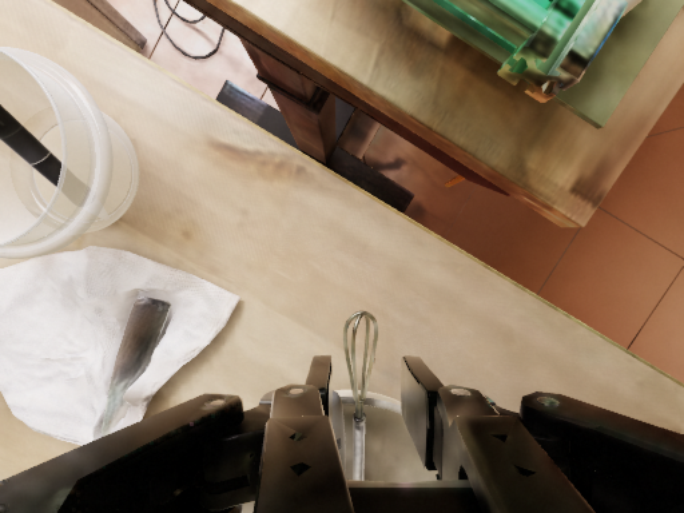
the white napkin at (74, 318) distance from lens (millimetres): 217
lens-to-surface at (282, 156) distance (millimetres): 210
distance between the surface at (282, 156) and the white napkin at (74, 318) (millimetres): 164
the slim metallic utensil at (361, 398) or the surface at (413, 457) farther away: surface at (413, 457)
camera depth of the surface at (569, 342) (millimetres): 220
